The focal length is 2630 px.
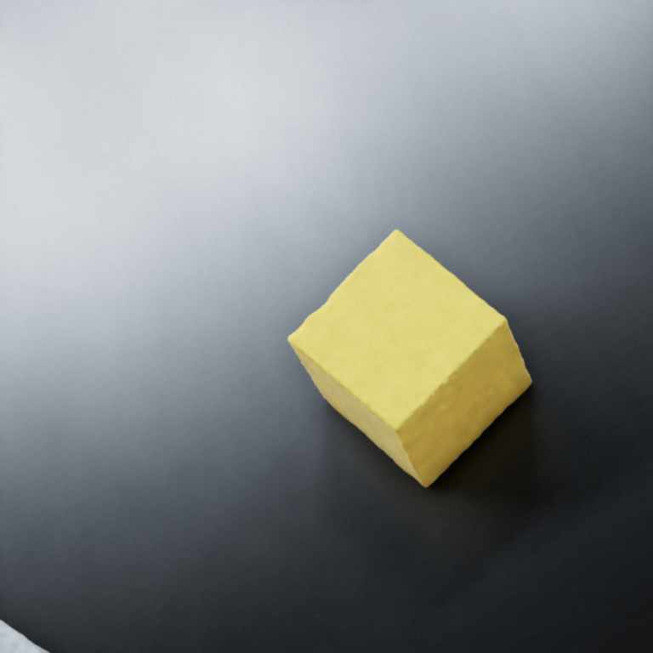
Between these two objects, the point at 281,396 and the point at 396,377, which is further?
the point at 281,396

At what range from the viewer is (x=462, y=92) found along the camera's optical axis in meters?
0.635

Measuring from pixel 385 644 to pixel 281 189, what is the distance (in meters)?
0.120

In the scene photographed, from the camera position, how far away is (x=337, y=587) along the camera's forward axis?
0.589 meters

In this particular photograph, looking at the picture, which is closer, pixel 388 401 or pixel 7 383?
pixel 388 401

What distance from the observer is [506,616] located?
0.577 m

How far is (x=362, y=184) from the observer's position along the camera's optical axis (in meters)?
0.631

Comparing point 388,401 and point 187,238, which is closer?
point 388,401

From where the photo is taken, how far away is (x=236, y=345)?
621 millimetres

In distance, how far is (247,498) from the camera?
60.3cm

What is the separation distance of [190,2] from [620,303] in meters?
0.143

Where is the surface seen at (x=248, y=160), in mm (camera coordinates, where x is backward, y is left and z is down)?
(-642, 19, -41)

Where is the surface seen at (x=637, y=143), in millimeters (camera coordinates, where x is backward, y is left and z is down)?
(-618, -73, -43)

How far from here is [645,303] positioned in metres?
0.600

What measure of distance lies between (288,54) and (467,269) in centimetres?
7.8

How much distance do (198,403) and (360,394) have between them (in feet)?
0.201

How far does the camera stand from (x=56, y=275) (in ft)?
2.103
